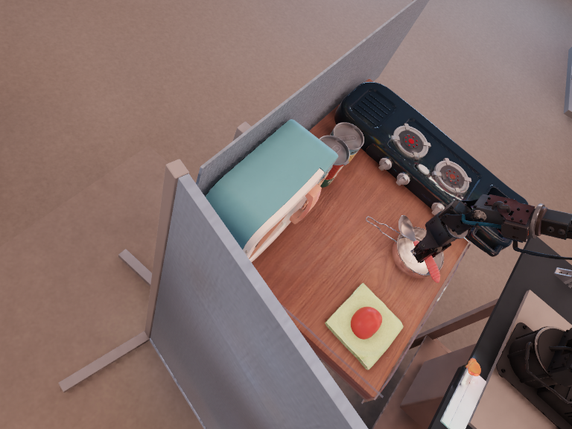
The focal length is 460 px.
camera to the tomato @ <363, 322> distance pls
Options: 75.6 centimetres | 119.7 centimetres

75.6 centimetres

camera to the microwave @ <264, 204> distance pls
Options: 118.4 centimetres | 36.6 centimetres | 65.8 centimetres

65.8 centimetres

camera to the yellow-green cloth @ <366, 354> distance pls
Options: 127.6 centimetres | 75.4 centimetres

75.4 centimetres

